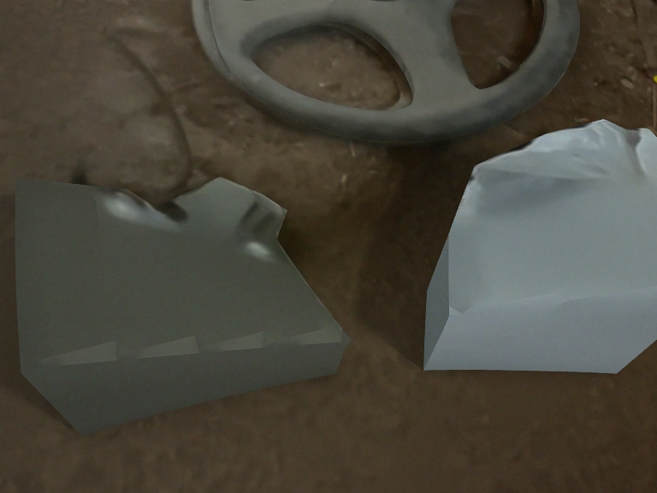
> Which object lies further away from the lens, the white bag located at (583,264) or the grey handwheel located at (460,111)?
The grey handwheel
> Which object lies further away from the lens, the surface at (509,363) or the surface at (648,249)?
The surface at (509,363)
> Which object lies further away from the lens, the surface at (83,331) or the surface at (225,15)?
The surface at (225,15)
> Which object lies further away from the lens, the surface at (156,397) or the surface at (373,130)?
The surface at (373,130)
> the camera and the surface at (110,366) less than 700 mm apart? Return a boolean.
True
> The surface at (648,249) from the white bag located at (583,264), distance, in mm?
48 mm
